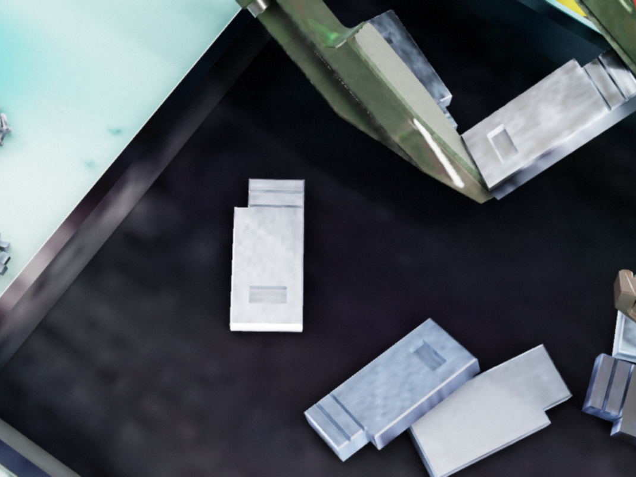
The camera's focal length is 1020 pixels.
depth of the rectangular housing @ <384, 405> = 253 millimetres
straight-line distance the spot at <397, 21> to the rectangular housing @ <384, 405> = 115 millimetres
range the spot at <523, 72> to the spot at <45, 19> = 143 millimetres
